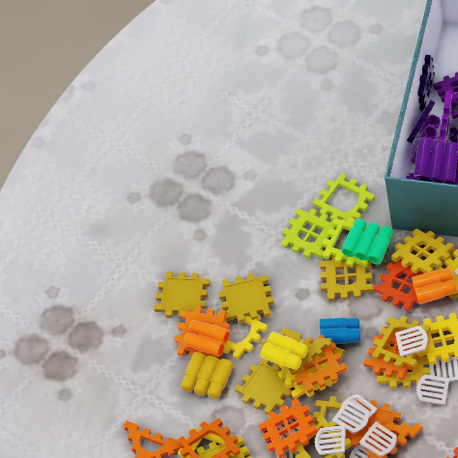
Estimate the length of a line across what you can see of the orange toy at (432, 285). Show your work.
Actual size ~ 4.0 cm
Endpoints: (415, 290), (452, 280)
Size in the image = sqrt((452 - 415)**2 + (290 - 280)**2) = 38 px
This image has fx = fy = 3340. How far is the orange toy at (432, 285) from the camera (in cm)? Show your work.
Distance from the camera = focal length * actual size / size in the image = 3340 * 4.0 / 38 = 351.6 cm
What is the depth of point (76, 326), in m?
3.54
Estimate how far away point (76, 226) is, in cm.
361.5
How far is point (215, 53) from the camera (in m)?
3.75
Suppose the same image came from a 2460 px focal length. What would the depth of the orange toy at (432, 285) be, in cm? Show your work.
Distance from the camera = focal length * actual size / size in the image = 2460 * 4.0 / 38 = 258.9 cm
